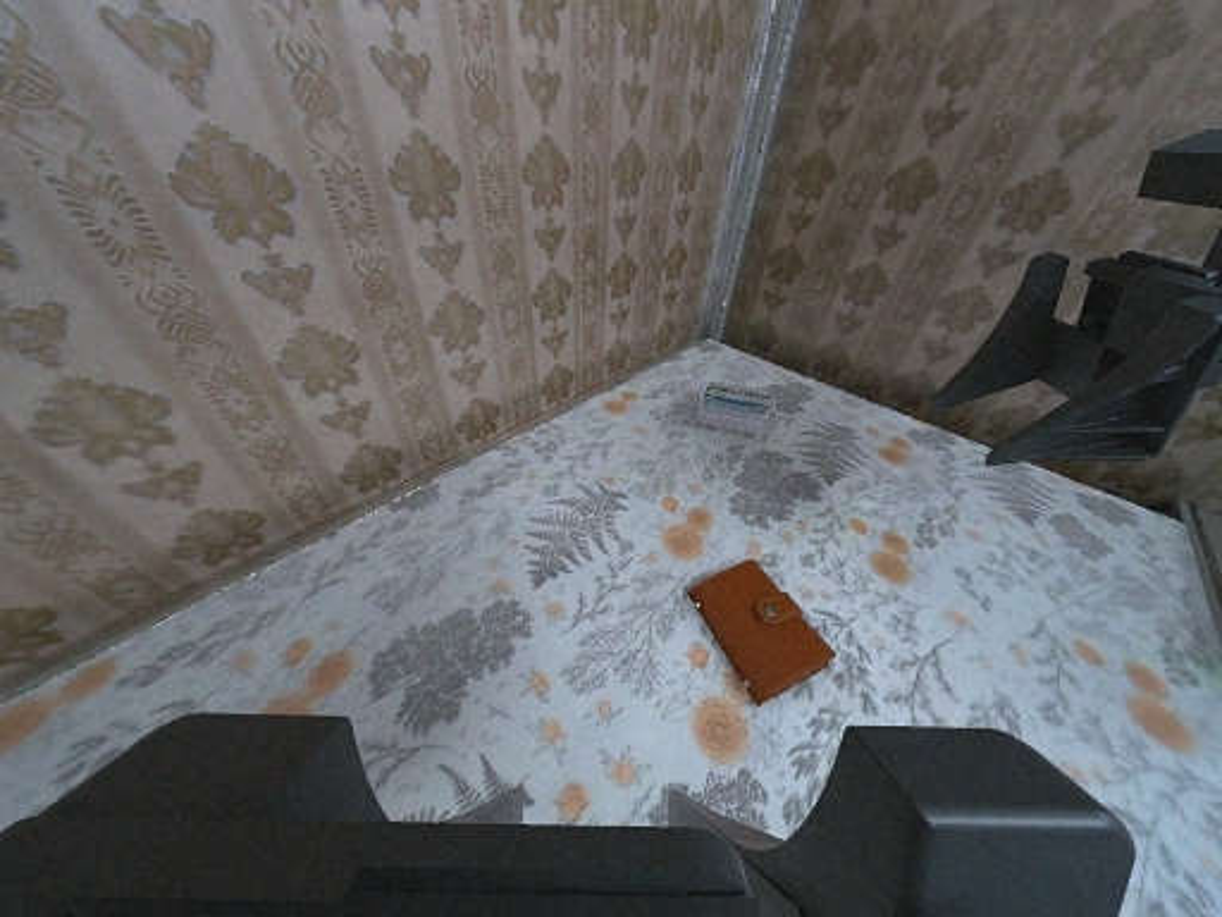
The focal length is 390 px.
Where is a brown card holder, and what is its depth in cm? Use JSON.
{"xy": [731, 605], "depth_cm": 34.8}
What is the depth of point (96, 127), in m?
0.23
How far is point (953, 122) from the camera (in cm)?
50.4
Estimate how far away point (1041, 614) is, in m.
0.38
